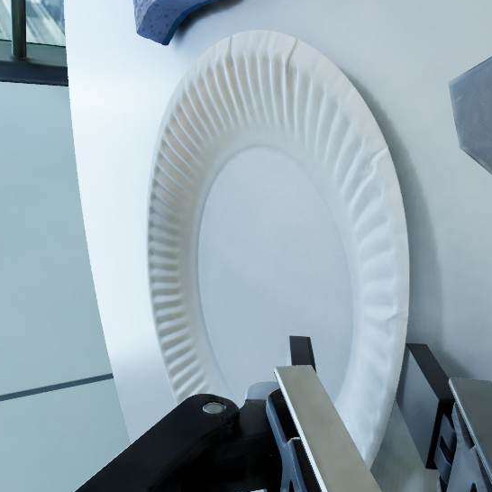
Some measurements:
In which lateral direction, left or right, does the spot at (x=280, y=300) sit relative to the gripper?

To line up with the spot at (x=280, y=300), the gripper must shift left.

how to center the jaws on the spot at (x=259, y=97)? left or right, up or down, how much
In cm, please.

Lining the jaws up with the spot at (x=259, y=97) requires a translation of 3.3 cm left and 8.2 cm up.

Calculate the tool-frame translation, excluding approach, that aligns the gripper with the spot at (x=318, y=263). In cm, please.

To line the gripper up with the spot at (x=318, y=263) in its own frame, it should move 0.7 cm left and 1.8 cm up.

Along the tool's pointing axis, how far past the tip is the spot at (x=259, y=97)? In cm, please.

The spot at (x=259, y=97) lies ahead of the gripper tips, along the gripper axis, by 8.7 cm.

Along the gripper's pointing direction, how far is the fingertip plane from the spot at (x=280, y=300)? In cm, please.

Counting only the direction the gripper points, the spot at (x=280, y=300) is ahead of the jaw tips by 7.9 cm.

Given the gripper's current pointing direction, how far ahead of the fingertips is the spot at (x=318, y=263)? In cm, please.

In the gripper's forward direction, the gap from the tips to the spot at (x=318, y=263) measures 5.8 cm.

